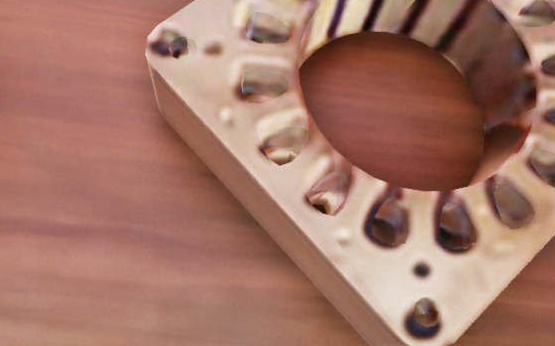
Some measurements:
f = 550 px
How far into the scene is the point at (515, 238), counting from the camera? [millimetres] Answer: 95 millimetres
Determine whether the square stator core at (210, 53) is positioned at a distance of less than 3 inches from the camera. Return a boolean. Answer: false
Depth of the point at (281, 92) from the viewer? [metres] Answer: 0.106 metres
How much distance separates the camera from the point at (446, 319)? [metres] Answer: 0.090 metres
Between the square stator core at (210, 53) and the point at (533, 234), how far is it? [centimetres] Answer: 6.6 centimetres
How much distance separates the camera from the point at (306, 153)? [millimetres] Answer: 96 millimetres
